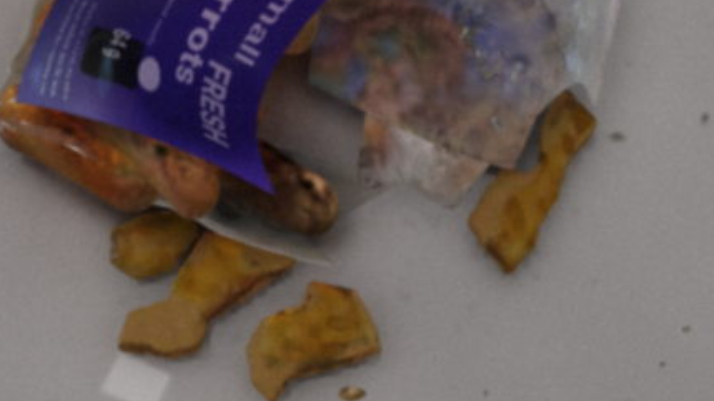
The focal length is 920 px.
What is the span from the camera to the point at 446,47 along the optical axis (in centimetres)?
19.3

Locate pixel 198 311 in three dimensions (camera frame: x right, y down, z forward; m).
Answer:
(-0.030, 0.021, 0.172)

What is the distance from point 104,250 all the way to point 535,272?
0.281 ft

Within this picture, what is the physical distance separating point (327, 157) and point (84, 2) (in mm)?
58

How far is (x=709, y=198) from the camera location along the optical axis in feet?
0.629

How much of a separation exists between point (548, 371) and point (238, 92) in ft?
0.267

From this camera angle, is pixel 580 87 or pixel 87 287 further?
pixel 580 87

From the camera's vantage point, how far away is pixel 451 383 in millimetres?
175

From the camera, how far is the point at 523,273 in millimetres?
184

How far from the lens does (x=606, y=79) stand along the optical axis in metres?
0.199

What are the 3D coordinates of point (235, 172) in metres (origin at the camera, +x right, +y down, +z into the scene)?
(-0.020, -0.005, 0.150)

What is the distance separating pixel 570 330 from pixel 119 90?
0.317ft

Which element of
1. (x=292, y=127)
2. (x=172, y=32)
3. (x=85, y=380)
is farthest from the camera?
(x=292, y=127)

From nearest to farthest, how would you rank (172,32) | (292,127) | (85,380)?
(172,32) → (85,380) → (292,127)

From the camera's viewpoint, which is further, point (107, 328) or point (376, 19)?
point (376, 19)

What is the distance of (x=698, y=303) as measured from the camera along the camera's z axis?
0.184 metres

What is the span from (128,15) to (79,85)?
0.015 metres

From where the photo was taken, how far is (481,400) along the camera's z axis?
0.573ft

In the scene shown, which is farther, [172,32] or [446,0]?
[446,0]

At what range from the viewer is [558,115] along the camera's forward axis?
0.629 ft

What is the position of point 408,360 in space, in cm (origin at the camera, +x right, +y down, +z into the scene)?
(1.0, 3.1, 17.6)

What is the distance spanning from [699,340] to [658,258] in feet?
0.057

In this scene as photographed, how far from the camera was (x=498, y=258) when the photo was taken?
0.594ft
